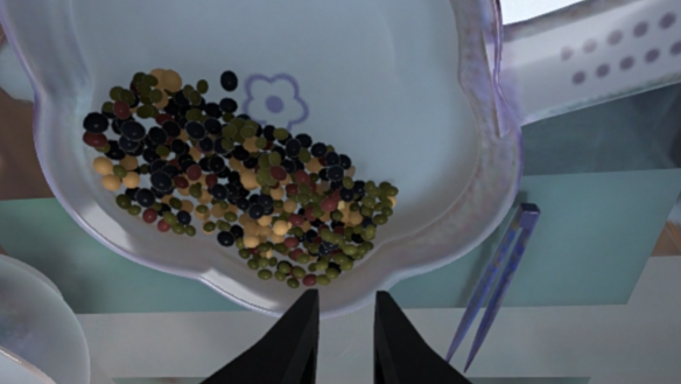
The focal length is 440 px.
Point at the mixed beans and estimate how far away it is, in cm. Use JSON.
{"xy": [210, 139], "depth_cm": 13.8}
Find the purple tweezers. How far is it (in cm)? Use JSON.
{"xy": [527, 221], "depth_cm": 17.1}
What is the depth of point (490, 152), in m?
0.13
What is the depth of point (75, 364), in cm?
19.0
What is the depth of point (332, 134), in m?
0.16
